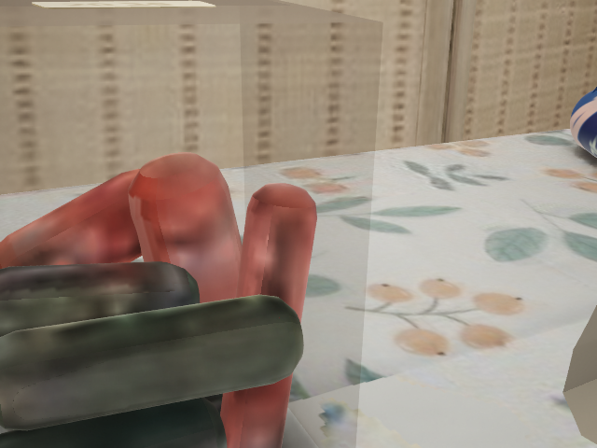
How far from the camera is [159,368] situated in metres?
0.16

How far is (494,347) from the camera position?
0.27m

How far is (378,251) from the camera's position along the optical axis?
34.3cm

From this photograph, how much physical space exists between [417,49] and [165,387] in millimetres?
591

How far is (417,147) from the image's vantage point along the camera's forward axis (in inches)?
20.05

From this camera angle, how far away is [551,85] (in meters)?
0.87

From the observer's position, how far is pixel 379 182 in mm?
437

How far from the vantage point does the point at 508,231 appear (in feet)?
1.22

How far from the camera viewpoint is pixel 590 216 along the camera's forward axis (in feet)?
1.31

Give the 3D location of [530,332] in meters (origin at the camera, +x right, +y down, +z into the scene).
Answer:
(0.083, 0.039, 0.278)

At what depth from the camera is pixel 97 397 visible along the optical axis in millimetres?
155

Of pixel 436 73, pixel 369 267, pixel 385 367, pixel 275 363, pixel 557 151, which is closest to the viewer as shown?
pixel 275 363

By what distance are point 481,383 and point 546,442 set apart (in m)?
0.03

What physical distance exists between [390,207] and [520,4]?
473mm

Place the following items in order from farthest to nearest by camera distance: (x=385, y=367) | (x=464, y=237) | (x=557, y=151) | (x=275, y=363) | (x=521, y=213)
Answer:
(x=557, y=151) → (x=521, y=213) → (x=464, y=237) → (x=385, y=367) → (x=275, y=363)

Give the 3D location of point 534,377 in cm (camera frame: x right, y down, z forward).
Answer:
(7.6, 4.9, 24.9)

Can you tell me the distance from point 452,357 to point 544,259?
105 mm

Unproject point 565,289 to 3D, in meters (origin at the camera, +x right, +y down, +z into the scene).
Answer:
(0.108, 0.027, 0.313)

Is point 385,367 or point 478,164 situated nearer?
point 385,367

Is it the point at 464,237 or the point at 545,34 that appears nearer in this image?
the point at 464,237

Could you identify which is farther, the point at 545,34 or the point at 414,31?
the point at 545,34
